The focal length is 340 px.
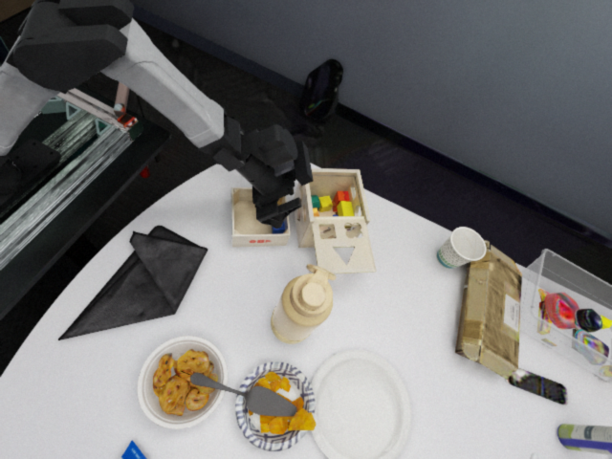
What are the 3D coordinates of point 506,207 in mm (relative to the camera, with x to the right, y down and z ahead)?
(1209, -136, 2062)

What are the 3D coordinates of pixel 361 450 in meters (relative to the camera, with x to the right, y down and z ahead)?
(0.110, 0.436, 0.673)

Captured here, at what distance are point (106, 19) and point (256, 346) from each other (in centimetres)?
60.6

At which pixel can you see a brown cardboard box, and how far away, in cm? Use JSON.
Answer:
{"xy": [493, 310], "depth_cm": 78.9}

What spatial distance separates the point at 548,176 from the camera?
1871 mm

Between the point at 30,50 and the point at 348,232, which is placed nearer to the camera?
the point at 30,50

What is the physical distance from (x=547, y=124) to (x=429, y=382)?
4.997ft

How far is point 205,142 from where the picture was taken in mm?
550

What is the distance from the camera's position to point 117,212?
5.152 ft

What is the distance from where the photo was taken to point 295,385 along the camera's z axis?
69.6 centimetres

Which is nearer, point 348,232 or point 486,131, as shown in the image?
point 348,232

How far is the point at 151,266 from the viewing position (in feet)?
2.426

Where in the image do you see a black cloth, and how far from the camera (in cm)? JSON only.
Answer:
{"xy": [126, 303], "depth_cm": 70.7}

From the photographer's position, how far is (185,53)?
2124mm

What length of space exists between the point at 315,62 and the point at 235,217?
1412 mm

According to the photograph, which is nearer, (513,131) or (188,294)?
(188,294)

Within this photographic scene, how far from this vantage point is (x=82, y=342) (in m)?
0.665

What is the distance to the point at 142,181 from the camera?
1669 millimetres

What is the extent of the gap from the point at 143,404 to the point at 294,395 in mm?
278

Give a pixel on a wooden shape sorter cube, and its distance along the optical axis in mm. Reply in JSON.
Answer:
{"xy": [345, 178], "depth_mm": 826}
